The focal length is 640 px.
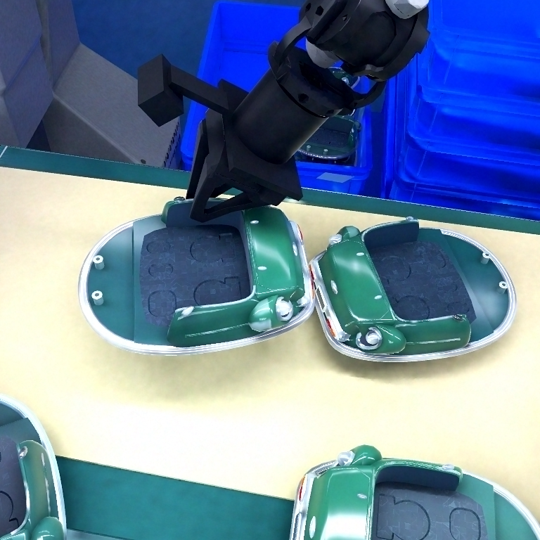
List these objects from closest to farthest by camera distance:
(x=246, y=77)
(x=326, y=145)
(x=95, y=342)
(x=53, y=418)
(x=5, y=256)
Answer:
(x=53, y=418) → (x=95, y=342) → (x=5, y=256) → (x=326, y=145) → (x=246, y=77)

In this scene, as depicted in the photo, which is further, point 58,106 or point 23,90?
point 58,106

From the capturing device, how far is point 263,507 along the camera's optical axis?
51.1cm

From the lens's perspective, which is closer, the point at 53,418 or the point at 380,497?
the point at 380,497

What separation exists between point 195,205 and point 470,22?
2.755 ft

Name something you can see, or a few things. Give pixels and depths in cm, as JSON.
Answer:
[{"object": "green shell", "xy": [232, 277], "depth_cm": 54.2}]

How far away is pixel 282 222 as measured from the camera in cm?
54.6

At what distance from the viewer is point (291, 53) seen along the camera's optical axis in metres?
0.471

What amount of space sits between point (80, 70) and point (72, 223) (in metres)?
0.669

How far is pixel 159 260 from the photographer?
0.549 m

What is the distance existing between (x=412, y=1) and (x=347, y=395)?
327mm

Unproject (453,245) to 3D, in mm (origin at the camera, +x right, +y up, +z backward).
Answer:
(184, 25, -644)

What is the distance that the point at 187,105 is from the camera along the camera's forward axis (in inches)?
75.76

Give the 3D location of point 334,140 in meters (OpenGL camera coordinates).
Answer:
(0.139, 0.278, -1.389)

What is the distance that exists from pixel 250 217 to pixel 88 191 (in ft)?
0.808

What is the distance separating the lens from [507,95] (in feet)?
3.346

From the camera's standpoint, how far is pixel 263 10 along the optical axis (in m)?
1.684

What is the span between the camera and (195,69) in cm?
203.4
